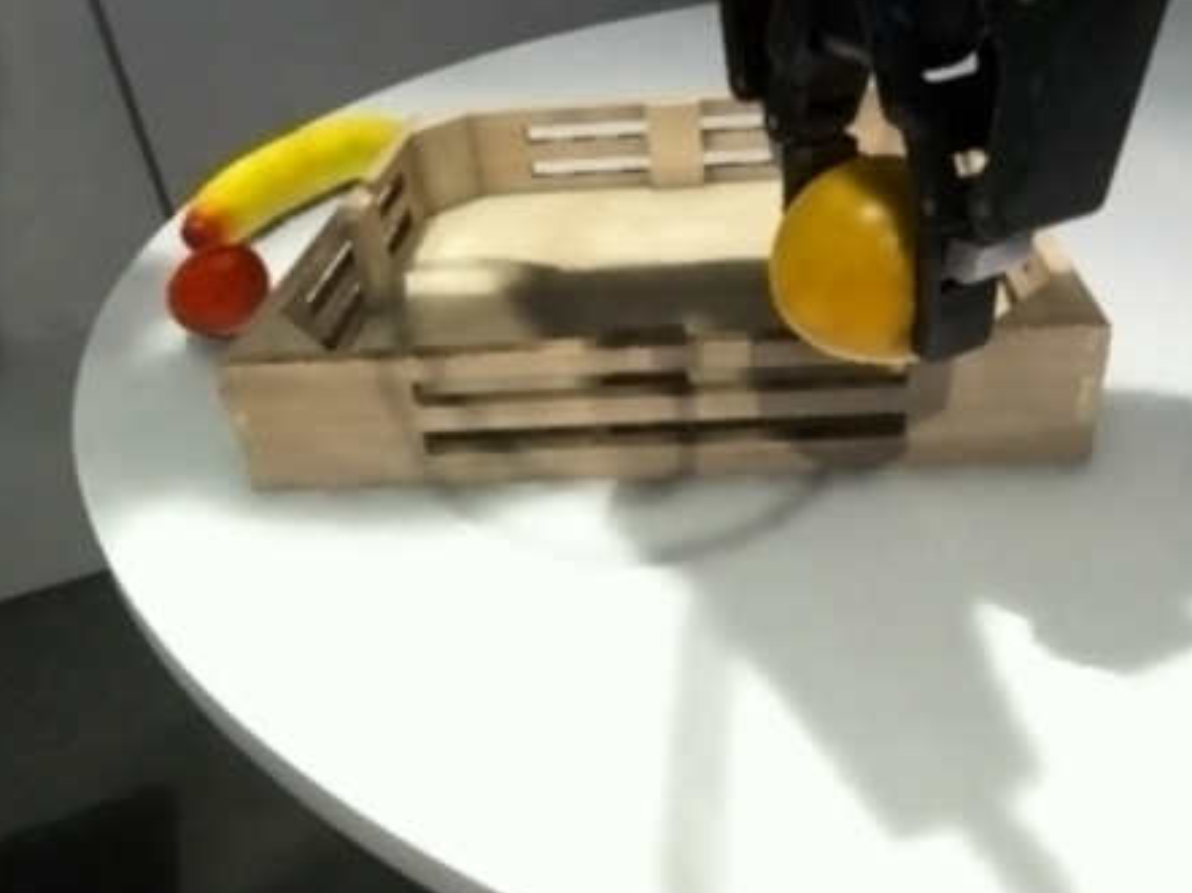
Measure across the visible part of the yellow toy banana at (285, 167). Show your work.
Actual size ~ 3.7 cm
Opposite edges: (273, 143), (303, 202)
Size in pixels = sqrt((303 - 273)**2 + (202 - 143)**2) = 66 px
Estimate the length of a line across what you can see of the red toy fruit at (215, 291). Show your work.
Actual size ~ 4.9 cm
Opposite edges: (181, 326), (255, 251)
Size in pixels = sqrt((255 - 181)**2 + (326 - 251)**2) = 105 px
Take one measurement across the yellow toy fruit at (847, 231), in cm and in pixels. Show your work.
Actual size ~ 5.2 cm
Opposite edges: (840, 355), (852, 159)
Size in pixels = sqrt((852 - 840)**2 + (355 - 159)**2) = 196 px
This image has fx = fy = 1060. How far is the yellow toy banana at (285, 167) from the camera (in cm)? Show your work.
Distance from the camera = focal length * actual size / size in pixels = 1060 * 3.7 / 66 = 59.4 cm
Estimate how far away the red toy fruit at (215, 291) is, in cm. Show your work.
Distance from the camera = focal length * actual size / size in pixels = 1060 * 4.9 / 105 = 49.5 cm
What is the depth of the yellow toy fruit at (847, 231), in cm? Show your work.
Distance from the camera = focal length * actual size / size in pixels = 1060 * 5.2 / 196 = 28.1 cm
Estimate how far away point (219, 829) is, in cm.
115.8
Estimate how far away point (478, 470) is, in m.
0.380
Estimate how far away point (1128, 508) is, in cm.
34.6
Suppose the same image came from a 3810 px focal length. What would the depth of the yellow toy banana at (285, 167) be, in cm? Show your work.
Distance from the camera = focal length * actual size / size in pixels = 3810 * 3.7 / 66 = 213.6 cm
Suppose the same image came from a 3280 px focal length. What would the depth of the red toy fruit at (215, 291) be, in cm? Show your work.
Distance from the camera = focal length * actual size / size in pixels = 3280 * 4.9 / 105 = 153.1 cm
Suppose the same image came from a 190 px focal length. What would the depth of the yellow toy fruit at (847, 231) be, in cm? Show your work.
Distance from the camera = focal length * actual size / size in pixels = 190 * 5.2 / 196 = 5.0 cm
